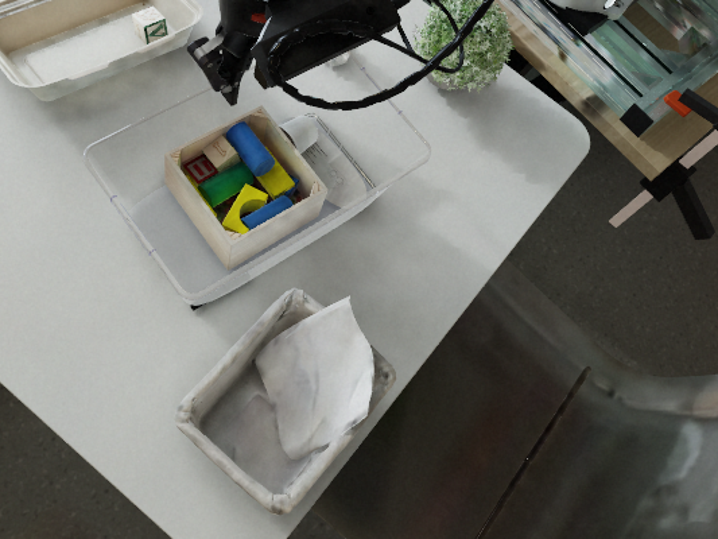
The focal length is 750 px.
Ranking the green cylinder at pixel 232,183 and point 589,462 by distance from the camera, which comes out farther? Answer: Point 589,462.
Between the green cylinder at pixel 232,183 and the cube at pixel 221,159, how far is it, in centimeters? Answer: 3.0 cm.
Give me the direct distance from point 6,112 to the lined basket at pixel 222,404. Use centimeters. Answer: 43.3 cm.
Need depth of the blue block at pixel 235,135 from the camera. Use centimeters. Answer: 85.2 cm.
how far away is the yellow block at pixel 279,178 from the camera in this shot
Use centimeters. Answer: 86.9 cm.
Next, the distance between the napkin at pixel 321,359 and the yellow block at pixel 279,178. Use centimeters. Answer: 23.0 cm.
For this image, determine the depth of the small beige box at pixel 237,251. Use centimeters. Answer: 81.4 cm.
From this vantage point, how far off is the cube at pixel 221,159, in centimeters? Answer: 84.7 cm.
